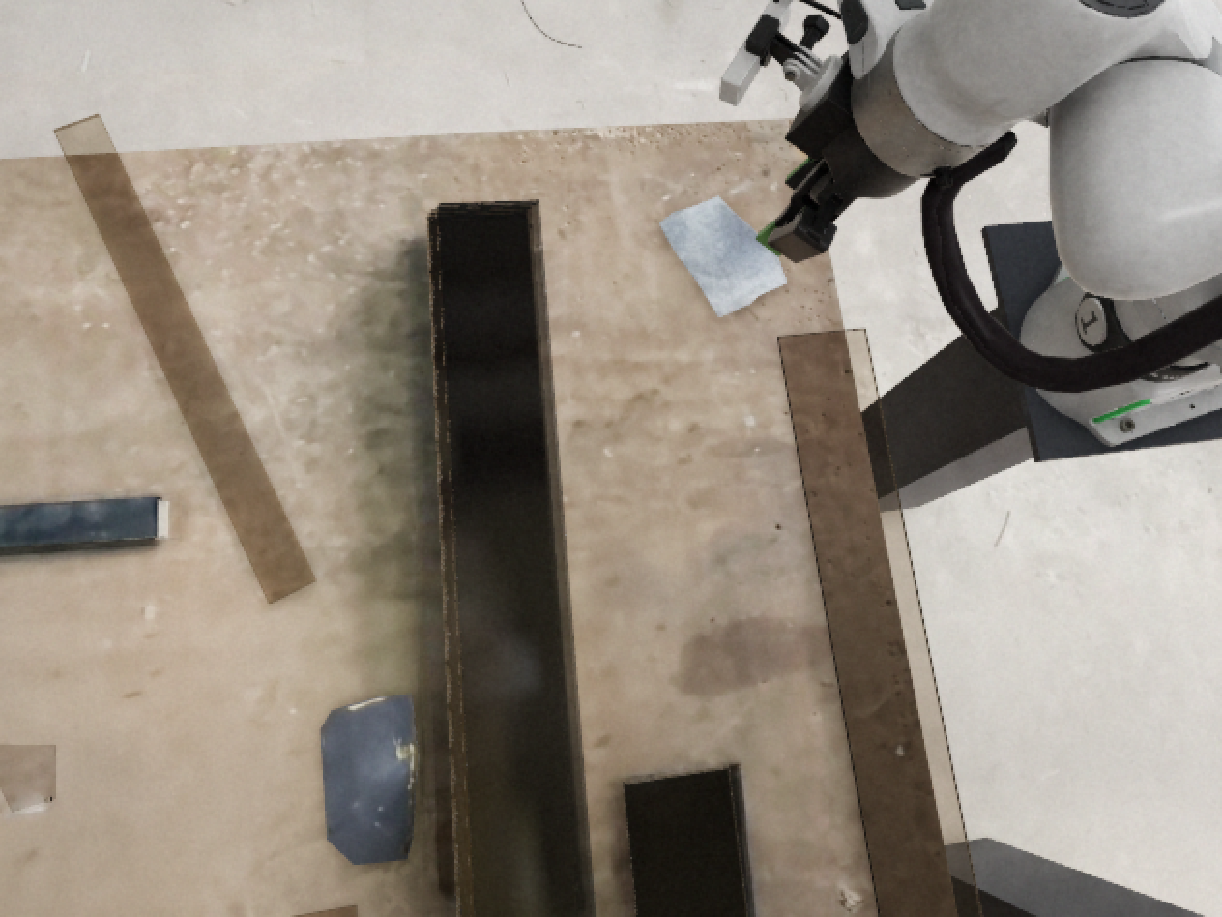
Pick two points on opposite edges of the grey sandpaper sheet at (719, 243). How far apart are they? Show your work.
Actual size ≈ 10.8 cm
Edge pixels: (694, 206), (755, 298)
Apparent size = √((755 − 694)² + (298 − 206)²) = 110 px
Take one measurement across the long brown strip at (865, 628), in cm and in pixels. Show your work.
Actual size ≈ 8.9 cm
Edge pixels: (829, 635), (924, 618)
Apparent size = √((924 − 829)² + (635 − 618)²) = 97 px
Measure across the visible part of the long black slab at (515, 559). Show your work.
Actual size ≈ 8.8 cm
Edge pixels: (456, 563), (568, 557)
Apparent size = √((568 − 456)² + (563 − 557)²) = 112 px
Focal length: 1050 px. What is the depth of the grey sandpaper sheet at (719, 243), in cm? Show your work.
Distance from the camera = focal length × actual size ÷ apparent size = 1050 × 10.8 ÷ 110 = 103.1 cm
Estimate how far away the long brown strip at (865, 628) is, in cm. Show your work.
Distance from the camera = focal length × actual size ÷ apparent size = 1050 × 8.9 ÷ 97 = 96.3 cm
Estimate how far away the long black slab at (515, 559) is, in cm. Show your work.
Distance from the camera = focal length × actual size ÷ apparent size = 1050 × 8.8 ÷ 112 = 82.5 cm
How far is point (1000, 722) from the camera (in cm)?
172.1
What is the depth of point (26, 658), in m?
0.823
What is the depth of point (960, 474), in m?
1.435
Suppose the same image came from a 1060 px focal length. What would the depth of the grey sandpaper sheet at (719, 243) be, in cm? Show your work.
Distance from the camera = focal length × actual size ÷ apparent size = 1060 × 10.8 ÷ 110 = 104.1 cm
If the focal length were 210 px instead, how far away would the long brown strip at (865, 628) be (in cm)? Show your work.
Distance from the camera = focal length × actual size ÷ apparent size = 210 × 8.9 ÷ 97 = 19.3 cm
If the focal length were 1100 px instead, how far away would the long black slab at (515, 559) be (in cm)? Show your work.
Distance from the camera = focal length × actual size ÷ apparent size = 1100 × 8.8 ÷ 112 = 86.4 cm
